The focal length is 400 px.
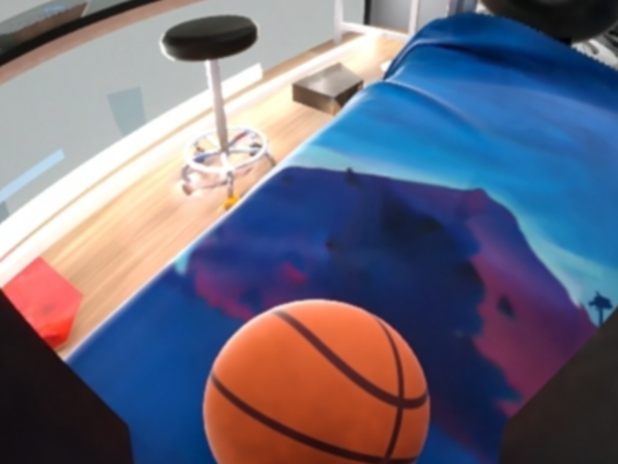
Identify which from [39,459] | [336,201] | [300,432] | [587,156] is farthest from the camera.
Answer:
[587,156]

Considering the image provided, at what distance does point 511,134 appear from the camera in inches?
10.72

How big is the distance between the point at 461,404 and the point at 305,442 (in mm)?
85

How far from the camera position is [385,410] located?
3.03 inches

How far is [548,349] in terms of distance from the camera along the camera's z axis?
144 millimetres

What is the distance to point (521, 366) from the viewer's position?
140 millimetres

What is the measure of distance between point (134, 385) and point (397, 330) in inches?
4.22

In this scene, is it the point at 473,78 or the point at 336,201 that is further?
the point at 473,78

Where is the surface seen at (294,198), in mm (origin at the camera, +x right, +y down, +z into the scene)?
(-8, -18, 215)

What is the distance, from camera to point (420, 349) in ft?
0.488

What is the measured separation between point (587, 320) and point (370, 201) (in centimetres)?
12.9

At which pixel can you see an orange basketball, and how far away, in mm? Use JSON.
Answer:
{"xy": [294, 395], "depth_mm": 76}

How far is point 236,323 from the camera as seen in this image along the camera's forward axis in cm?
15.8

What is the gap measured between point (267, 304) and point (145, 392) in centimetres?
6.2

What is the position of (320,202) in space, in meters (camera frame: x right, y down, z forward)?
(0.006, -0.016, 0.212)

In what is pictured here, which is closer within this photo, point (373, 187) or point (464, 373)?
point (464, 373)

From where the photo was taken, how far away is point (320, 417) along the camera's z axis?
73mm

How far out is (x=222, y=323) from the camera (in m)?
0.158
